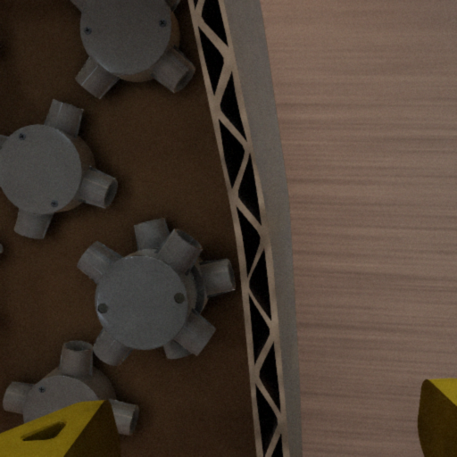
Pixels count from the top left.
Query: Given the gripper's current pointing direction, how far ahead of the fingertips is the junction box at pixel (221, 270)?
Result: 23.7 cm
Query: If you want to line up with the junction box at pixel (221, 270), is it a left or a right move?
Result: left
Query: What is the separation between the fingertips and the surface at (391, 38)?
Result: 32.7 cm
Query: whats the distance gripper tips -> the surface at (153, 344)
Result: 25.0 cm
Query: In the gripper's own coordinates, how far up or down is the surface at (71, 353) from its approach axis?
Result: down 18.0 cm
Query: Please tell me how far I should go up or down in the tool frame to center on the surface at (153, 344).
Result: down 14.6 cm
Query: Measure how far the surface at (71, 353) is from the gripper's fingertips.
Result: 31.3 cm
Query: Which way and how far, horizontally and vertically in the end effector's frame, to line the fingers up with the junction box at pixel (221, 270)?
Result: left 1.1 cm, then down 11.6 cm
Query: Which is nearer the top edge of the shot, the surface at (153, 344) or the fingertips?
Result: the surface at (153, 344)
